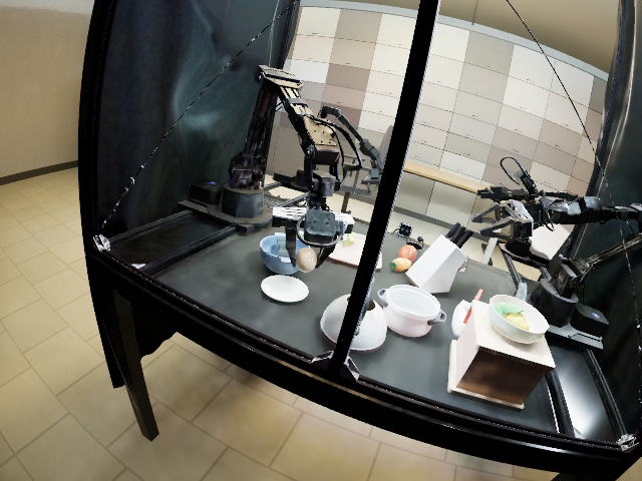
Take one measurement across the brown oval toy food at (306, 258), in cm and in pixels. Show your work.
Physical size ≈ 4.9 cm
Edges: (306, 247), (306, 272)
Size in pixels = 272 - 247 = 25 px
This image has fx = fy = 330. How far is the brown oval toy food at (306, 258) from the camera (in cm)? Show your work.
Distance from the camera = focal length · physical size / size in pixels = 330 · 4.9 / 25 = 64.7 cm
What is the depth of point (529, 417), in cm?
42.4
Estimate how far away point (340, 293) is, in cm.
71.1
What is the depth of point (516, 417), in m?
0.425
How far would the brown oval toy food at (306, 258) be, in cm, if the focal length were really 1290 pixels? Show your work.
Distance from the camera = focal length · physical size / size in pixels = 1290 · 4.9 / 25 = 252.8 cm
